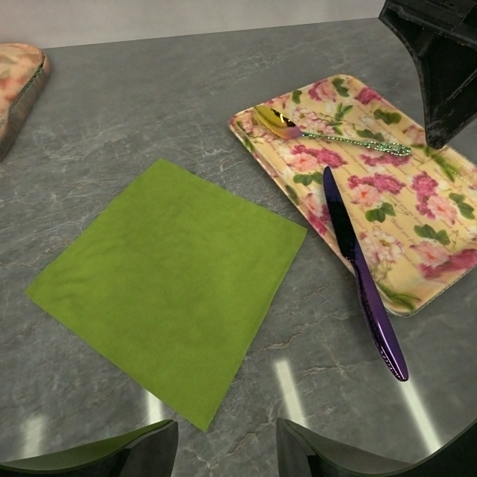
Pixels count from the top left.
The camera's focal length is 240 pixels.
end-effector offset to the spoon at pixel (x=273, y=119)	right: 52 millimetres, up: 179 millimetres, forward: 260 millimetres
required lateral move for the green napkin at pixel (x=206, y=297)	left
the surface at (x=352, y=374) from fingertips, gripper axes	right: 100 millimetres, down: 61 millimetres, forward: 92 millimetres
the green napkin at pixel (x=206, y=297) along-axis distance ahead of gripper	128 millimetres
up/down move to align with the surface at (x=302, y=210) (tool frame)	up: 67 millimetres
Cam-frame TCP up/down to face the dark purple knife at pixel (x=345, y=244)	up
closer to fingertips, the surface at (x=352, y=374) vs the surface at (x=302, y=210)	the surface at (x=352, y=374)
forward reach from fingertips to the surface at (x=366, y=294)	111 millimetres
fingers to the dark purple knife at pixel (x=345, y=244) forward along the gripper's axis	145 millimetres
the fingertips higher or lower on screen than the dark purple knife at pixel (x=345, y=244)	lower
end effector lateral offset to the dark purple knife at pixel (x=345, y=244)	right: 108 millimetres
